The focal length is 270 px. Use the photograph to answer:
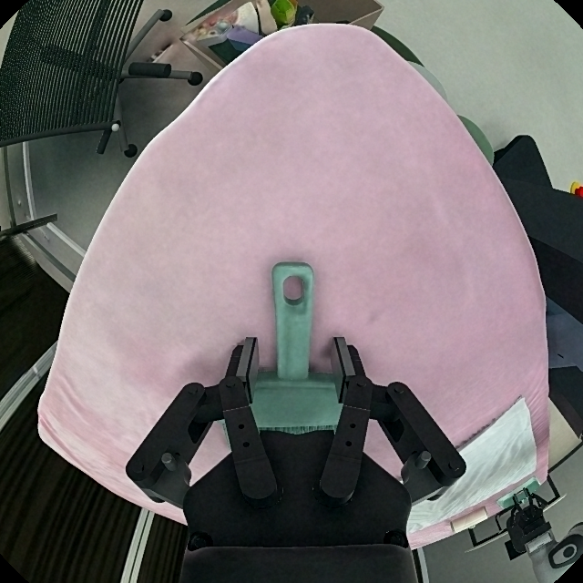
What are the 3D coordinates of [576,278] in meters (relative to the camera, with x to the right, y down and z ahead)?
(0.410, -0.019, 0.233)

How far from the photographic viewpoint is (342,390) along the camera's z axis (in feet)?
0.446

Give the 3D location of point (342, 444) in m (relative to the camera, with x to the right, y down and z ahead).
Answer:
(0.019, 0.057, 0.089)

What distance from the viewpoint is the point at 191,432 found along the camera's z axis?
0.383ft

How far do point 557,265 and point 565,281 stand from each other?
0.103ft

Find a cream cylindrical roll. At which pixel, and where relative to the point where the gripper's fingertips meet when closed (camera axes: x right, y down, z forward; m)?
(468, 518), offset (0.485, 0.587, 0.273)

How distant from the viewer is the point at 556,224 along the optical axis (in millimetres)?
272

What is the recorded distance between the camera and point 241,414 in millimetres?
102

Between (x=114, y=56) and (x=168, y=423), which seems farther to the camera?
(x=114, y=56)

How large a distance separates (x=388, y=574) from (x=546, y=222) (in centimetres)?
50.2

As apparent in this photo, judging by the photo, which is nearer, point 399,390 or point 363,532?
point 363,532

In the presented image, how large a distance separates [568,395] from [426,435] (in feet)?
2.513

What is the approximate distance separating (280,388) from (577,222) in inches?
18.86

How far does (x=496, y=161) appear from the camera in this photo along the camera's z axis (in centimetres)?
58.9

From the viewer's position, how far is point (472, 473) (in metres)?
0.292

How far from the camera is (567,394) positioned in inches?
15.84

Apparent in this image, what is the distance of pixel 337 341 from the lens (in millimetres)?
158

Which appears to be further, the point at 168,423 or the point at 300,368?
the point at 300,368
